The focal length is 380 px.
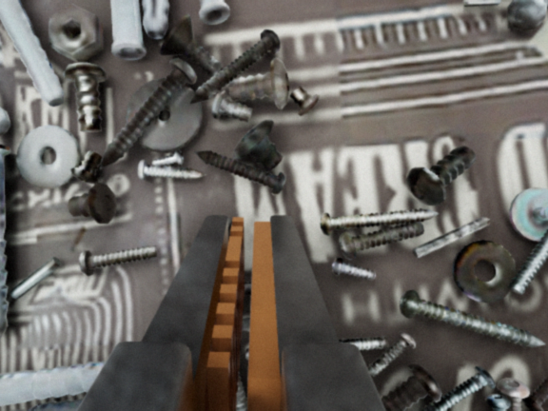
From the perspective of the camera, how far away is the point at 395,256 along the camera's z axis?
82 mm

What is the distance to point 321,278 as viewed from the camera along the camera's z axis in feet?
0.267

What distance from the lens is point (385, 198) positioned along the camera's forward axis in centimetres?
8.3

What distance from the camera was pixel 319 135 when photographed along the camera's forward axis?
0.084 meters

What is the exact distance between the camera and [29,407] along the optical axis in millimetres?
77

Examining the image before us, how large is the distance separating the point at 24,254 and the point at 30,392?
0.028m

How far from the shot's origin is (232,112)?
79 mm

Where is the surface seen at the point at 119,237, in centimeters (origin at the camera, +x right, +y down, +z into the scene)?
(-3.4, 0.7, 8.0)

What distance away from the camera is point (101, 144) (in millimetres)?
82

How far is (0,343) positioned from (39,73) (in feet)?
0.190

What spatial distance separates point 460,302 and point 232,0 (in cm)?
8.3

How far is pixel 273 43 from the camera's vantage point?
81 millimetres

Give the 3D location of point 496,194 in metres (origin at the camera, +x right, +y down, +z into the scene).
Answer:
(0.047, -0.002, 0.084)
